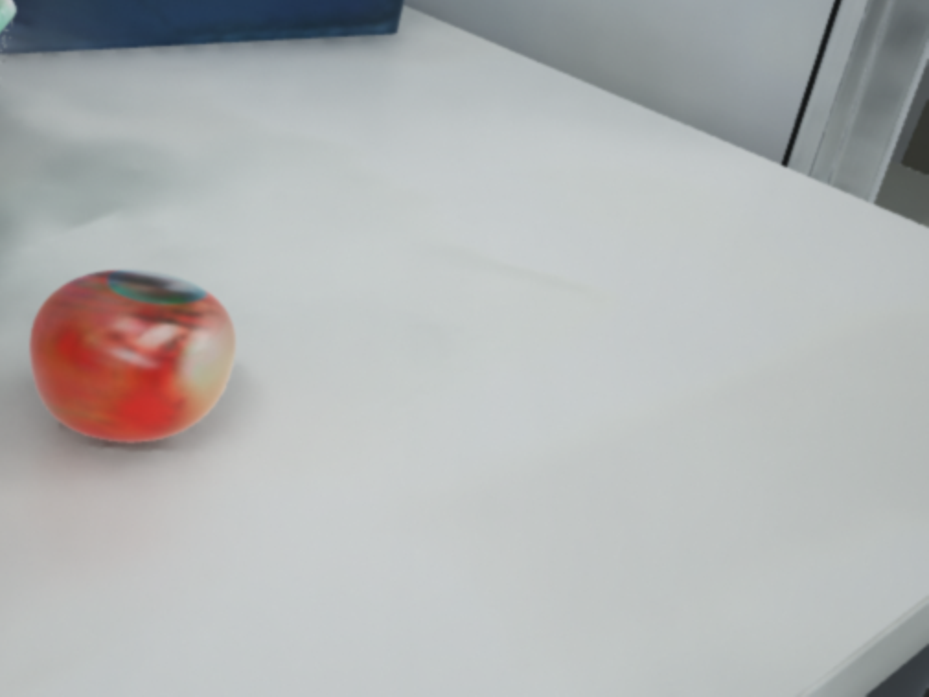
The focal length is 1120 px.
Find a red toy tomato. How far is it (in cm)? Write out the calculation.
Position in the image: (175, 374)
Opposite edges: (29, 355), (235, 355)
Size in the image = 235 - 29 = 206 px
Actual size ≈ 5.9 cm
Distance = focal length × actual size / size in the image = 1120 × 5.9 / 206 = 32.1 cm
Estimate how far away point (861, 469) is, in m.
0.395
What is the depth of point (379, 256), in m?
0.490
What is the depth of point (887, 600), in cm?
33.3
